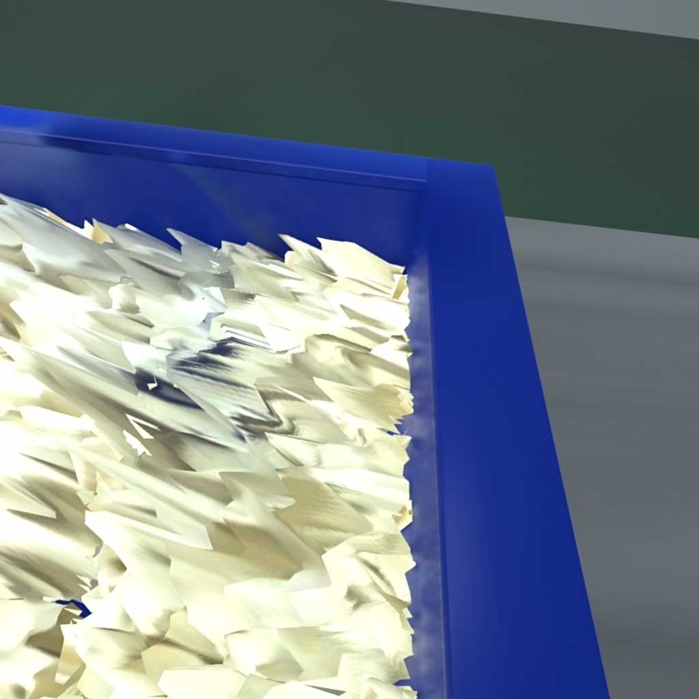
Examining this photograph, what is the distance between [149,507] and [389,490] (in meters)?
0.062

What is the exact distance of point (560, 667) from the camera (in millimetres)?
99

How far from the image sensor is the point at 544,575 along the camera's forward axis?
0.110 metres

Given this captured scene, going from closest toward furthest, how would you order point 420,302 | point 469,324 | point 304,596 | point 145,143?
point 304,596
point 469,324
point 420,302
point 145,143

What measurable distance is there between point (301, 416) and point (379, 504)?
0.108 ft

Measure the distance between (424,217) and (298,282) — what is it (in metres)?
0.054

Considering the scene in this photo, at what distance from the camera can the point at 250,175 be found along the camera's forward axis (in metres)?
0.213

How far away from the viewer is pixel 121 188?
22.0 cm

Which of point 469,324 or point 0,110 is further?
point 0,110

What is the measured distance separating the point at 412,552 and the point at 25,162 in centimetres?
19.0

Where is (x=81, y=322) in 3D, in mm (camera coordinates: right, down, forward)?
(-84, -8, 187)

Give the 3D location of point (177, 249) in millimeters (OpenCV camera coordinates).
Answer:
(-69, -40, 238)

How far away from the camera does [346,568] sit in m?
0.139

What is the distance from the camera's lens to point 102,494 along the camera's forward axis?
0.148m

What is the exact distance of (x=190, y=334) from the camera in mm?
195

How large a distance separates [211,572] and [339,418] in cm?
5.7

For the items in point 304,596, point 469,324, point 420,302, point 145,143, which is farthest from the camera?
point 145,143

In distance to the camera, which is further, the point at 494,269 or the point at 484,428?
the point at 494,269

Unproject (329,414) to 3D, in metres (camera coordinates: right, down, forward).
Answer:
(-0.006, 0.019, 0.173)

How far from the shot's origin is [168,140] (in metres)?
0.213

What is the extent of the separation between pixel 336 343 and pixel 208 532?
0.218ft

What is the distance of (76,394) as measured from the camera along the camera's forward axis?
0.501 ft

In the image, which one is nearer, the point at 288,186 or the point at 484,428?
the point at 484,428
